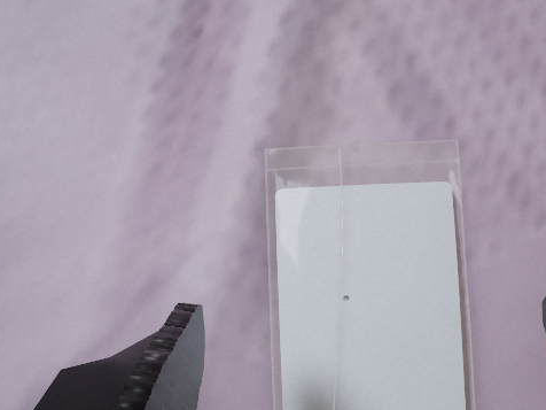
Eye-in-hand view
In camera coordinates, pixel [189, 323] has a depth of 12 centimetres.
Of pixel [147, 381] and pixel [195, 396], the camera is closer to pixel [147, 381].
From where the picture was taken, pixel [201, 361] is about 13 centimetres away.
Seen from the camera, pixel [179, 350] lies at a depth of 11 centimetres.
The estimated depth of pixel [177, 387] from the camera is 11 centimetres.
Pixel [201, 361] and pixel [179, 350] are 2 centimetres apart.
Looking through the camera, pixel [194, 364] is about 12 centimetres away.
